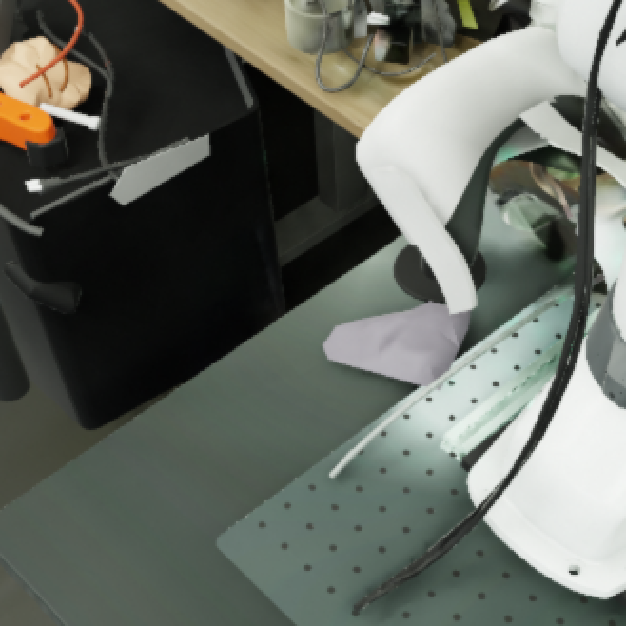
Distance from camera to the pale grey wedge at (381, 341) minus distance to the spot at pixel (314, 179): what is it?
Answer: -1.26 m
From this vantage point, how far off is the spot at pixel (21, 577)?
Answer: 0.95 m
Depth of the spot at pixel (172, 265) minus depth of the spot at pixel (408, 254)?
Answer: 0.71 m
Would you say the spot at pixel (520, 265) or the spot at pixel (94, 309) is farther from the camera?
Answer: the spot at pixel (94, 309)
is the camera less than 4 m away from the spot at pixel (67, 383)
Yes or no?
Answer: yes
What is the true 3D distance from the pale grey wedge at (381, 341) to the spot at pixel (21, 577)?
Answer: 0.35 m
